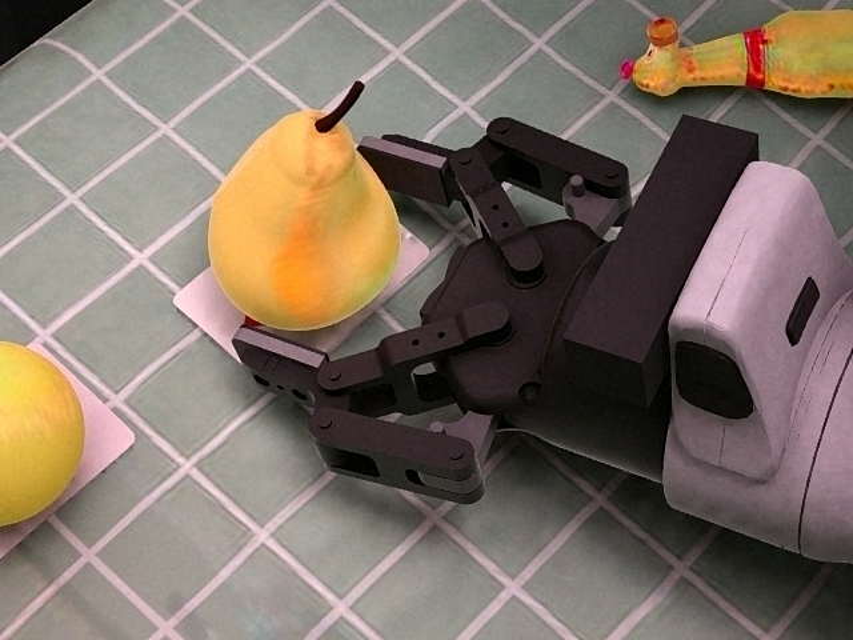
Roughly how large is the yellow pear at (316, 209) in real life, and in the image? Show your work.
Physical size ≈ 6.6 cm
Endpoints: (208, 237), (387, 192)
Size in the image = √((387 - 208)² + (237 - 192)²) = 185 px
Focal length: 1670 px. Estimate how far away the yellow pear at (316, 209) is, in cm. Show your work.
Depth = focal length · physical size / size in the image = 1670 · 6.6 / 185 = 59.6 cm
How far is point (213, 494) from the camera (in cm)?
59.9
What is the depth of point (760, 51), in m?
0.680
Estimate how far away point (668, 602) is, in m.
0.592
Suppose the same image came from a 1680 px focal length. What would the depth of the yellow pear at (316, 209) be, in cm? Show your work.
Depth = focal length · physical size / size in the image = 1680 · 6.6 / 185 = 59.9 cm
